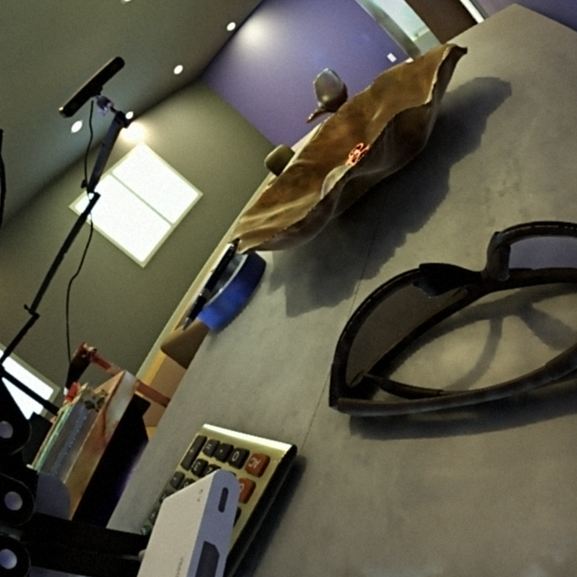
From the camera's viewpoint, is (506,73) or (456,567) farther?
(506,73)

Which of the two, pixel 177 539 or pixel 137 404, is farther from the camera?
pixel 137 404

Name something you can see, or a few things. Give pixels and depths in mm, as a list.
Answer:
- dark pen (209, 286): 390 mm
- black sunglasses (571, 261): 103 mm
- white adapter (203, 543): 63 mm
- wooden bowl (288, 218): 340 mm

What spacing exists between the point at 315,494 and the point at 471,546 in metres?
0.07

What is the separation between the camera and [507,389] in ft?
0.31

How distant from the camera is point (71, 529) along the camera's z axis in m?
0.07

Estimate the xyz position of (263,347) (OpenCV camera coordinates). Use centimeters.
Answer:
(-1.8, 4.3, 26.8)

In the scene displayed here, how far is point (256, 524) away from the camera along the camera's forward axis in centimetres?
13.4

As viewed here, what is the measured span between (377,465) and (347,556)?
36mm

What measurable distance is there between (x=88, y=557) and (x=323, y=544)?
0.08 metres

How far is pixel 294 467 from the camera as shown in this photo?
0.16 metres

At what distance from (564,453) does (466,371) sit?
0.168ft

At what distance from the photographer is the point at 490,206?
17.6 centimetres

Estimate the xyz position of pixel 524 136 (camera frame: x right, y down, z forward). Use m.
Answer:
(0.148, -0.100, 0.191)

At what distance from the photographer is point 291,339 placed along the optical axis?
0.24 m

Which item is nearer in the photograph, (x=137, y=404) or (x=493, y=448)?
(x=493, y=448)

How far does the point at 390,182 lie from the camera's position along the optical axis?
299 millimetres

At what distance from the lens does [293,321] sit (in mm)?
260
